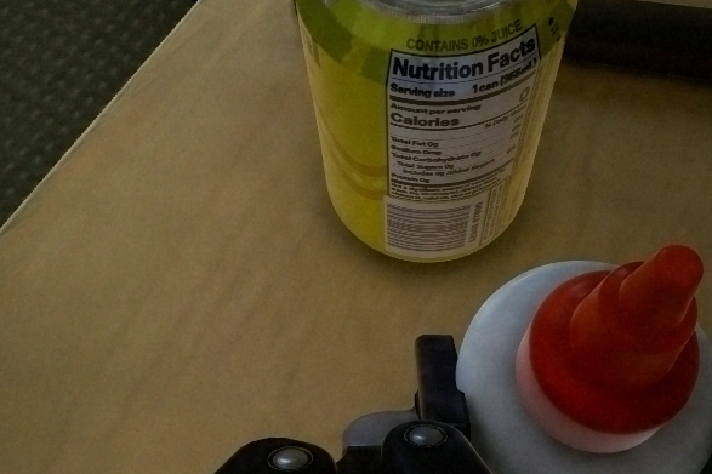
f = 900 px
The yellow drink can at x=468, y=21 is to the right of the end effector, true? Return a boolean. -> false
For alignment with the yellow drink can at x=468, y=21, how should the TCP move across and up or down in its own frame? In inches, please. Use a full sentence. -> The sideways and vertical offset from the gripper's axis to the yellow drink can at x=468, y=21 is 0.6 in left and 2.5 in up.
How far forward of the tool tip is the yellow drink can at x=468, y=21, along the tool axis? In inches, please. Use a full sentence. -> Along where the gripper points, the separation between its tips and the yellow drink can at x=468, y=21 is 1.3 in.
